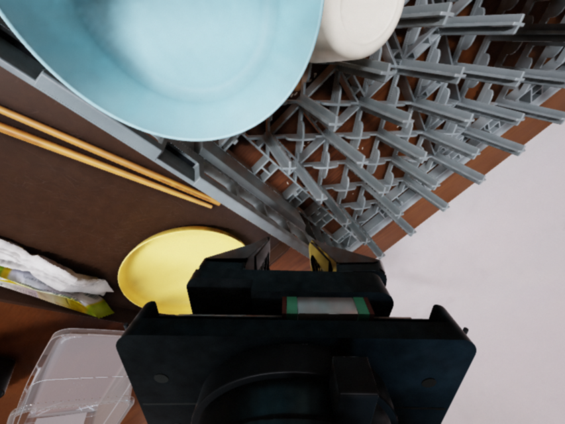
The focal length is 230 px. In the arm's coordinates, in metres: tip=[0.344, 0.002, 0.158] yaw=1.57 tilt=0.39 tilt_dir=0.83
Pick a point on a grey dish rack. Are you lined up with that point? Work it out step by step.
Grey dish rack: at (171, 154)
Going straight down, the gripper lands at: (251, 158)
Error right in the image ~ -0.071 m
Error up in the image ~ 0.050 m
Image right, in the arm's axes = (cos(yaw), sin(yaw)) = (cos(1.57), sin(1.57)) = (0.001, 1.000)
Image up, in the arm's axes = (-sin(yaw), cos(yaw)) = (-1.000, 0.001)
Move = error right * image right + error up * image up = -0.071 * (0.001, 1.000) + 0.050 * (-1.000, 0.001) = (-0.050, -0.071) m
Target = tip + move = (0.344, 0.002) + (-0.050, -0.071) = (0.294, -0.069) m
Distance to move = sqrt((-0.050)**2 + (-0.071)**2) = 0.087 m
Lined up (within 0.02 m)? 0.087 >= 0.02, so no
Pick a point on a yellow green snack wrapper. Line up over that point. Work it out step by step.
Yellow green snack wrapper: at (38, 287)
Going straight down, the gripper lands at: (251, 158)
Error right in the image ~ -0.269 m
Error up in the image ~ -0.114 m
Image right, in the arm's axes = (cos(yaw), sin(yaw)) = (cos(1.57), sin(1.57)) = (0.001, 1.000)
Image up, in the arm's axes = (-sin(yaw), cos(yaw)) = (-1.000, 0.001)
Move = error right * image right + error up * image up = -0.269 * (0.001, 1.000) + (-0.114) * (-1.000, 0.001) = (0.114, -0.269) m
Target = tip + move = (0.344, 0.002) + (0.114, -0.269) = (0.458, -0.267) m
Distance to move = sqrt(0.114**2 + (-0.269)**2) = 0.292 m
Lined up before moving (within 0.02 m)? 0.292 >= 0.02, so no
